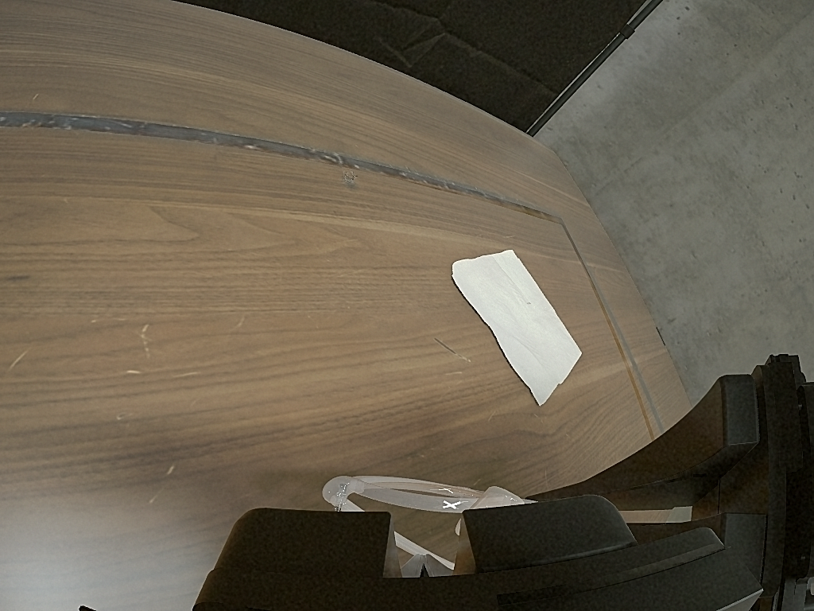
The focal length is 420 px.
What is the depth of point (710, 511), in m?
0.111
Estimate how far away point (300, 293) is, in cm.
27.1
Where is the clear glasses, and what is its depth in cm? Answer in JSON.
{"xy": [461, 499], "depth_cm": 11.2}
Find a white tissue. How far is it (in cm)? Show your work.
Pixel: (541, 361)
Edge pixels: (478, 257), (563, 381)
Apparent size = sqrt((563 - 478)**2 + (381 - 257)**2) = 150 px
Real size ~ 15.6 cm
Distance from the camera = focal length * real size / apparent size = 420 * 15.6 / 150 = 43.7 cm
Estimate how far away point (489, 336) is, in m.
0.370
